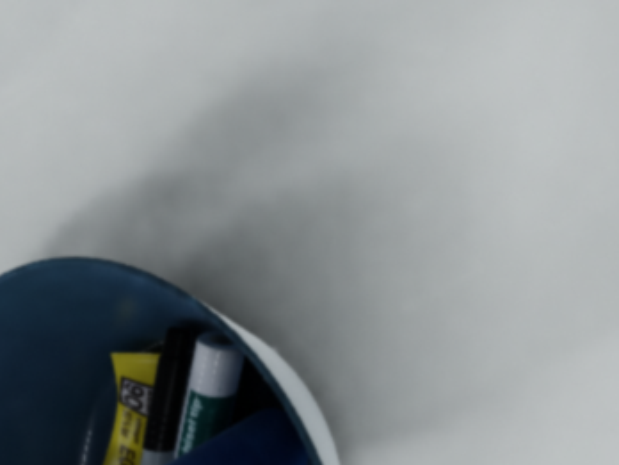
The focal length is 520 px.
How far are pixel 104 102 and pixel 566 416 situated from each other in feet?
0.74

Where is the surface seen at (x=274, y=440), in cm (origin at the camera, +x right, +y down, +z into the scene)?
(-1.1, 7.1, 17.7)

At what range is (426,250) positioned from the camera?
18.0 centimetres

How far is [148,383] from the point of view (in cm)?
21.7

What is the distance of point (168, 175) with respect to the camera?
22.8cm

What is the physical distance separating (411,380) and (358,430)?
0.093ft

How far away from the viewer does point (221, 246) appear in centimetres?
21.6

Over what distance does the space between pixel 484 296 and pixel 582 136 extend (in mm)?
60

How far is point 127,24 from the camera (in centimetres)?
24.0

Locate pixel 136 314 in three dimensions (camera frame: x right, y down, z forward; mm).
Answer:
(-66, 32, 205)

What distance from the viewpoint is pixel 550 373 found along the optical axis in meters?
0.16

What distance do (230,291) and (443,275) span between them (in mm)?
87

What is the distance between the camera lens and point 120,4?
242 mm

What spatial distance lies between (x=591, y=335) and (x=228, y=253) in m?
0.14

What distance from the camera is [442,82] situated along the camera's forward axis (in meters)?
0.18

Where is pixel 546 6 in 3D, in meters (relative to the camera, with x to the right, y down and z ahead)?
(0.077, -0.073, 0.165)

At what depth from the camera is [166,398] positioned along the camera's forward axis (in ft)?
0.65

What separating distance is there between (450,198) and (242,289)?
0.294 feet
